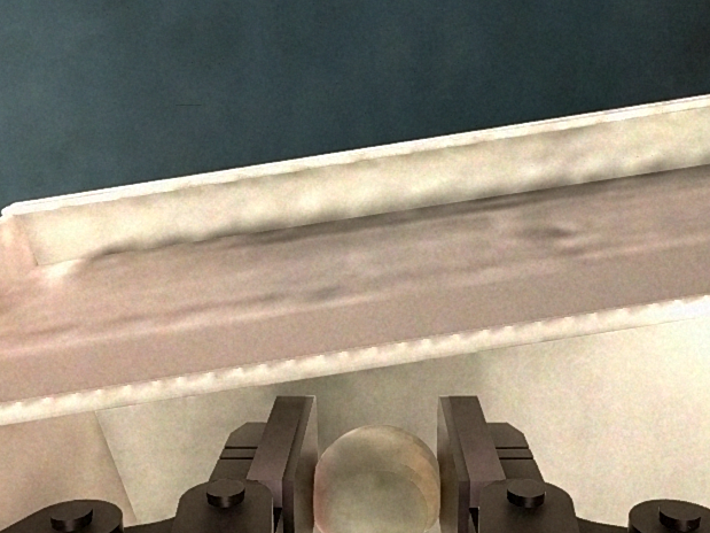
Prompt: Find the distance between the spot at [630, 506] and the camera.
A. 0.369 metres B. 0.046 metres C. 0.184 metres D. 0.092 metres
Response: C

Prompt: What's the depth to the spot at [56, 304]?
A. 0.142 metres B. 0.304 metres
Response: A

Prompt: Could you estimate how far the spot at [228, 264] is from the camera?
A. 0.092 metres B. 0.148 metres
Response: B

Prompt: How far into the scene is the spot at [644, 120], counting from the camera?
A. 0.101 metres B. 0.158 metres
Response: B

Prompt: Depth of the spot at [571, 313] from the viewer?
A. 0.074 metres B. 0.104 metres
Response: B

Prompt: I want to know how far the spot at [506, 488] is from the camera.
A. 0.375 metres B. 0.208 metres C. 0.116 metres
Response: C

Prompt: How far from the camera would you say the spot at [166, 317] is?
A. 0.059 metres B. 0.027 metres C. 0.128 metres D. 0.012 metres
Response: C

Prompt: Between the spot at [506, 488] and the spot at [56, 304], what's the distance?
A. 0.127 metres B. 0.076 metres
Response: B

